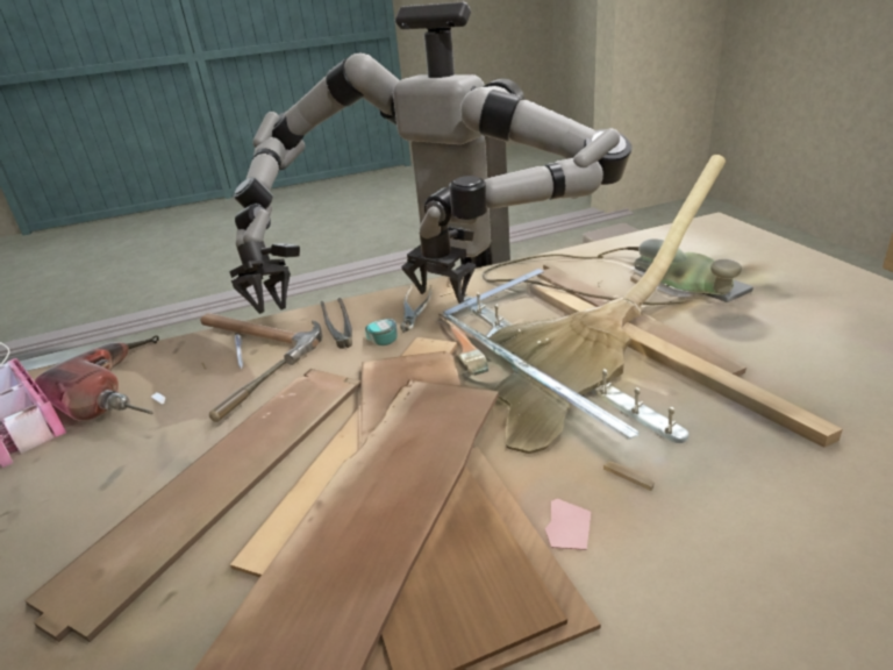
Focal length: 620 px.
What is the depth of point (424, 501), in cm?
83.3
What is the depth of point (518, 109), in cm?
117.3
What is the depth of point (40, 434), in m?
1.061
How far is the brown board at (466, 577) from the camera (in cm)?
74.1
